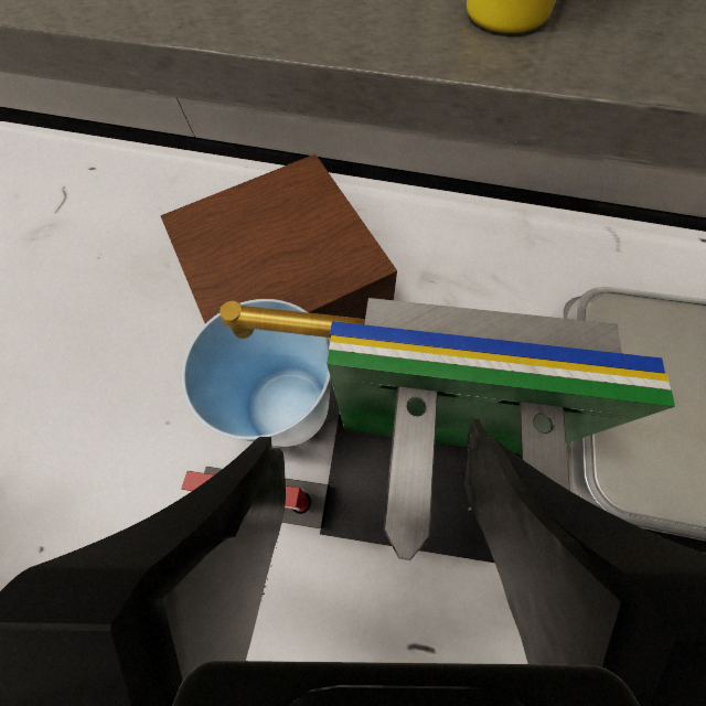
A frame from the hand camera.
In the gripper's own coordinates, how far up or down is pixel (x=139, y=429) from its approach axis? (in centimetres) 5.9 centimetres down
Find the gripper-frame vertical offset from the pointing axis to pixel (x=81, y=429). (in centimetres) 6.0 centimetres down
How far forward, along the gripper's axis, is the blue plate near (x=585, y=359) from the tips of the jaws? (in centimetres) 2.0 centimetres
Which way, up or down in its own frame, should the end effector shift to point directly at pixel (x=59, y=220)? up
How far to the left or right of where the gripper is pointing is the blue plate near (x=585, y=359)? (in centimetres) 7.6 centimetres right
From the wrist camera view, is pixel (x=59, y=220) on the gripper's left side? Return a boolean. true
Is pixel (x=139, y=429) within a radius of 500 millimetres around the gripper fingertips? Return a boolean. true
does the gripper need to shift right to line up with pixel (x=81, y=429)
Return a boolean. false
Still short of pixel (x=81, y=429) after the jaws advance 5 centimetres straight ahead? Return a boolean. true
